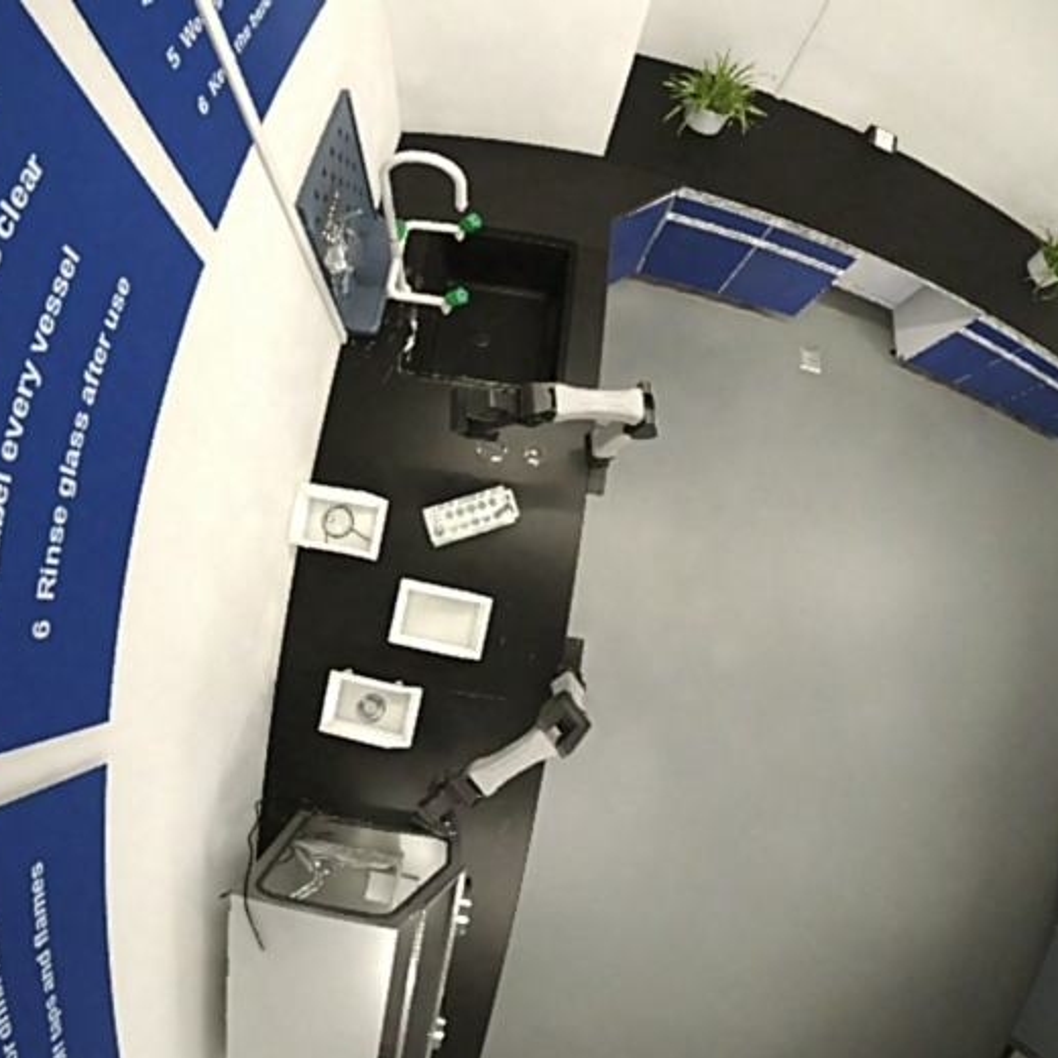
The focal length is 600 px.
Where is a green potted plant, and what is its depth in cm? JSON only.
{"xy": [702, 114], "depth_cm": 153.7}
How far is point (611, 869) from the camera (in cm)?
228.0
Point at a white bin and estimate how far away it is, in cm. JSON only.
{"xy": [460, 633], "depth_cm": 154.6}
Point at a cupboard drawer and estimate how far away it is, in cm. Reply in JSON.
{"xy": [800, 237], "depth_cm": 173.9}
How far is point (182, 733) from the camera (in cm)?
97.8
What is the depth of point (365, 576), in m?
1.557
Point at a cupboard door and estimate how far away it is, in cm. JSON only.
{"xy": [711, 265], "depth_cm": 210.4}
